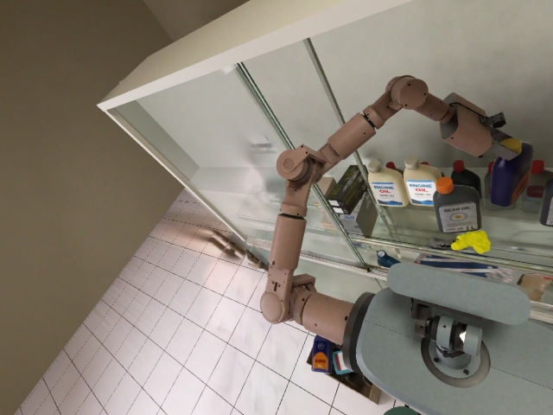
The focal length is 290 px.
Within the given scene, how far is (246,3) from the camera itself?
0.829 m

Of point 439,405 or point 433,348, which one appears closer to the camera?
point 439,405

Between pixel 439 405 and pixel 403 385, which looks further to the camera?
pixel 403 385

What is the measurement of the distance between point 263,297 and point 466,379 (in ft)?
1.416

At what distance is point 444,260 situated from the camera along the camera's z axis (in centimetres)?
126.8

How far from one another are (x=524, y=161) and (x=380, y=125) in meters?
0.411

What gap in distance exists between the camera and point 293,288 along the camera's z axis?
74.2 centimetres

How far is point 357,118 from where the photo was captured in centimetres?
65.5

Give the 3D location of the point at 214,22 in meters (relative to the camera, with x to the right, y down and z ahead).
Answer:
(-0.198, -0.594, 0.919)

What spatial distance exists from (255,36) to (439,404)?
0.690 metres

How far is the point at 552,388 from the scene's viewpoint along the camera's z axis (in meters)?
0.371

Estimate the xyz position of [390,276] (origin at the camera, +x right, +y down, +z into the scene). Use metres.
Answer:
(0.161, 0.098, 0.408)

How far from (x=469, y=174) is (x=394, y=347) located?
3.256ft

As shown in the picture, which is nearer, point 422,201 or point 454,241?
point 454,241

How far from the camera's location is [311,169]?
2.133 ft

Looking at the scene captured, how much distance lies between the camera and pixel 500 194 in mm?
799

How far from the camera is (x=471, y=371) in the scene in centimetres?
42.0
